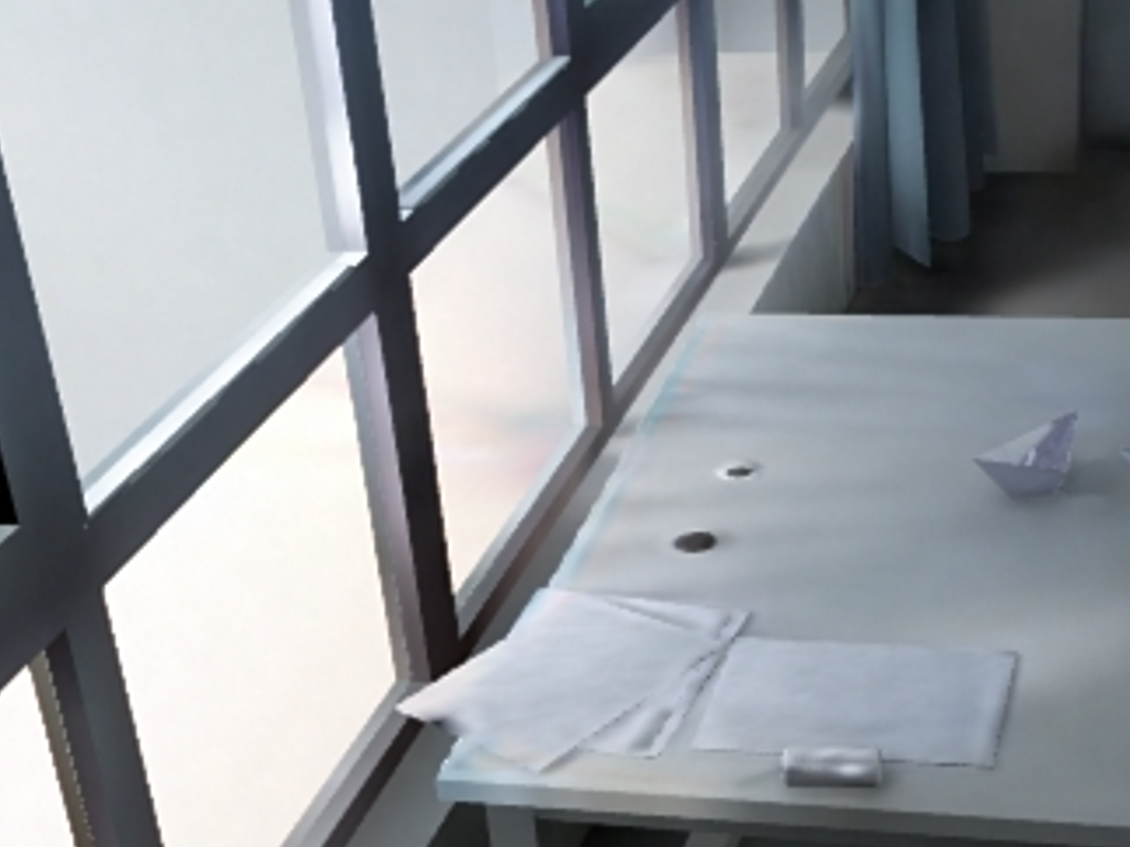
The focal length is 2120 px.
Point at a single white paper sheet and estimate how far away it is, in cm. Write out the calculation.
Pixel: (844, 684)
Edges: (714, 692), (1003, 709)
Span in the image = √((1003 - 714)² + (709 - 692)²) = 289 px
Real span ≈ 29.1 cm
Distance from the camera = focal length × real span / span in the image = 2120 × 29.1 / 289 = 213.5 cm
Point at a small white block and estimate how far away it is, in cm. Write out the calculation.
Pixel: (862, 761)
Edges: (780, 766), (881, 766)
Span in the image = 881 - 780 = 101 px
Real span ≈ 9.5 cm
Distance from the camera = focal length × real span / span in the image = 2120 × 9.5 / 101 = 199.4 cm
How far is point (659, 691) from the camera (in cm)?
217.9
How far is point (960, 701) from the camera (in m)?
2.11
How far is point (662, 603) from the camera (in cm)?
233.8
